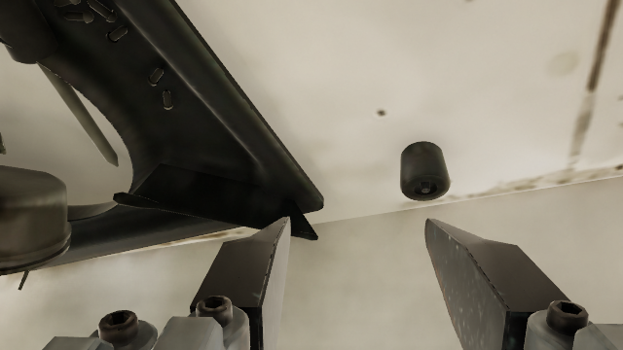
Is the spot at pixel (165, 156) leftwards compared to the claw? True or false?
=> true
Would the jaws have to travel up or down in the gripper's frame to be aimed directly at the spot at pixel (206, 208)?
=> down
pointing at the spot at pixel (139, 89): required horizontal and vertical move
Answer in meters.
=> 0.080 metres left / 0.035 metres up
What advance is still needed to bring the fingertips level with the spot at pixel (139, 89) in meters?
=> roughly 0.047 metres
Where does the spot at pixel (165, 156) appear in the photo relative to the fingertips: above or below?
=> above
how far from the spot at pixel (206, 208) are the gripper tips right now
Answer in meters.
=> roughly 0.090 metres
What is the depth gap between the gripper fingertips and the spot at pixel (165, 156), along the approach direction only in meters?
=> roughly 0.074 metres
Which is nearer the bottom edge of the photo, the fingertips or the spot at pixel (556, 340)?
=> the spot at pixel (556, 340)
